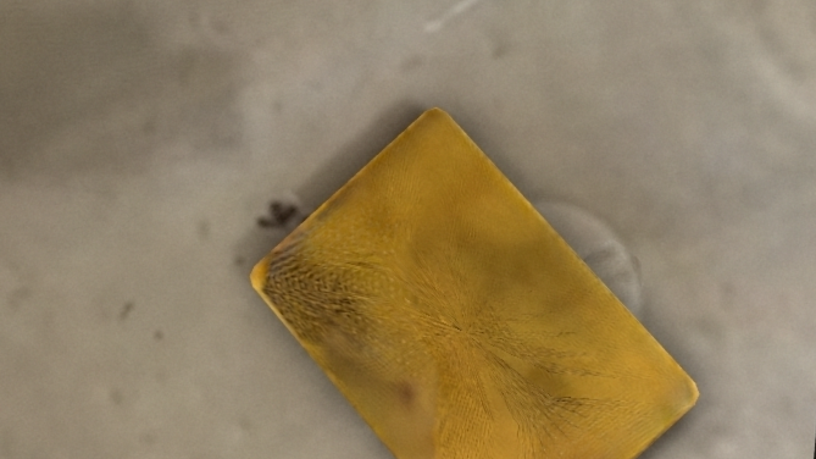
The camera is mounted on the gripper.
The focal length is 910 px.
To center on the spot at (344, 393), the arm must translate left.
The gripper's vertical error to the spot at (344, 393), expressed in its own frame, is 0.067 m down.
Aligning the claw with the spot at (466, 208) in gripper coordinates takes 0.007 m to the right and 0.019 m down.
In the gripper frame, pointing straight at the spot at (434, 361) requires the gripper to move down.
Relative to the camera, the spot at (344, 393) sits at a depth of 0.243 m.
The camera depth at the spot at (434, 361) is 0.242 m.
